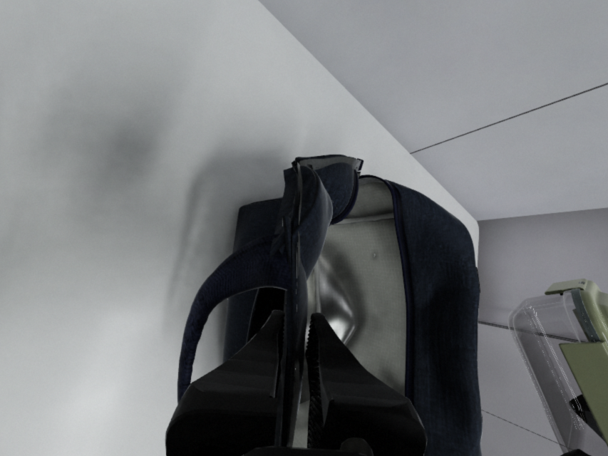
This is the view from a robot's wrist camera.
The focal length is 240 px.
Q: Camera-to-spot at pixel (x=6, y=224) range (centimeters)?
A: 14.2cm
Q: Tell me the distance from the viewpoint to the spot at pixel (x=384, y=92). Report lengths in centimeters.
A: 37.5cm
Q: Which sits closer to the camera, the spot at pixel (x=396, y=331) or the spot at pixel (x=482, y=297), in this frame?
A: the spot at pixel (x=396, y=331)
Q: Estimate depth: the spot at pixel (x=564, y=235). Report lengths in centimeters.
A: 58.8cm
